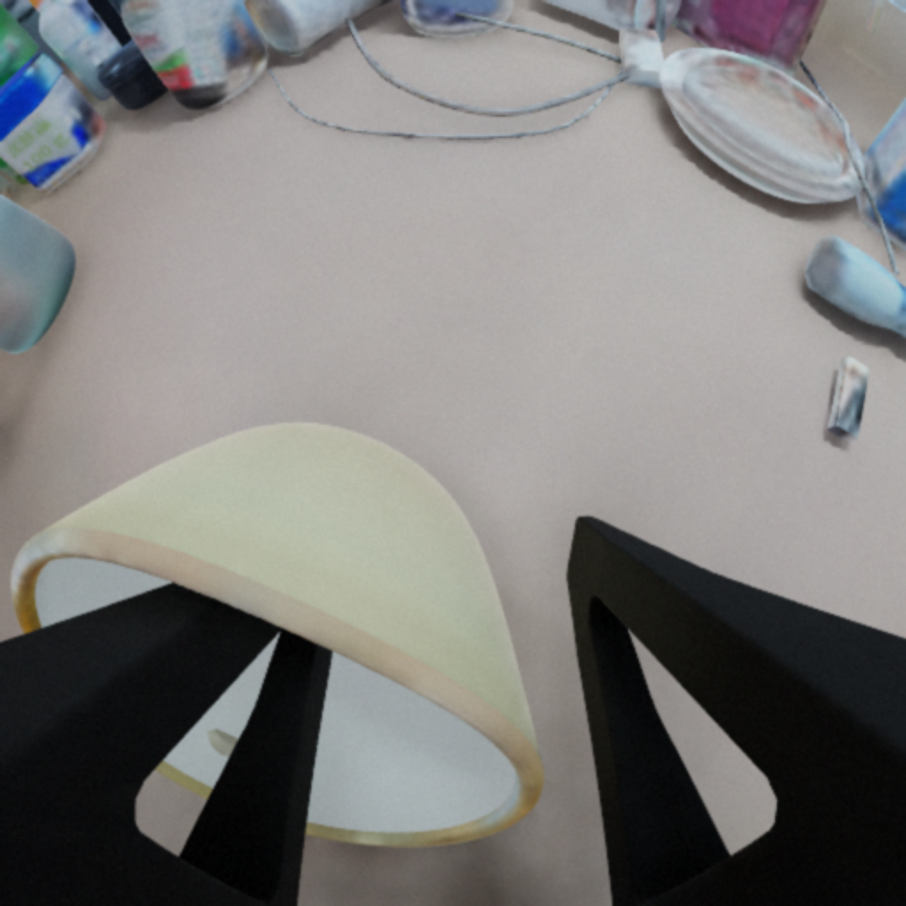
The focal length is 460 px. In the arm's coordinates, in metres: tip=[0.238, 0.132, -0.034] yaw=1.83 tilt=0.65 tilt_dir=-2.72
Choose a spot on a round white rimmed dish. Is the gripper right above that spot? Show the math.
Round white rimmed dish: pixel (781, 137)
Spot straight below the gripper: (461, 546)
Offset right in the image ≈ 0.135 m
Offset up in the image ≈ 0.155 m
Image right, in the arm's axes = (cos(yaw), sin(yaw)) = (cos(1.83), sin(1.83)) = (-0.256, 0.967)
Image up, in the arm's axes = (-sin(yaw), cos(yaw)) = (-0.967, -0.256)
Move = offset right × image right + offset up × image up = 0.135 × (-0.256, 0.967) + 0.155 × (-0.967, -0.256) = (-0.184, 0.091) m
Goal = tip + move = (0.238, 0.132) + (-0.184, 0.091) = (0.054, 0.223) m
Length of the move = √((-0.184)² + 0.091²) = 0.205 m
Lined up (within 0.02 m)? 0.205 ≥ 0.02, so no
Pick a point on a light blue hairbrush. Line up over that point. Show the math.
Light blue hairbrush: pixel (883, 296)
Spot straight below the gripper: (461, 546)
Offset right in the image ≈ 0.143 m
Offset up in the image ≈ 0.072 m
Image right, in the arm's axes = (cos(yaw), sin(yaw)) = (cos(1.83), sin(1.83)) = (-0.256, 0.967)
Image up, in the arm's axes = (-sin(yaw), cos(yaw)) = (-0.967, -0.256)
Move = offset right × image right + offset up × image up = 0.143 × (-0.256, 0.967) + 0.072 × (-0.967, -0.256) = (-0.106, 0.120) m
Goal = tip + move = (0.238, 0.132) + (-0.106, 0.120) = (0.132, 0.252) m
Length of the move = √((-0.106)² + 0.120²) = 0.160 m
Lined up to begin with (within 0.02 m)? 0.160 ≥ 0.02, so no
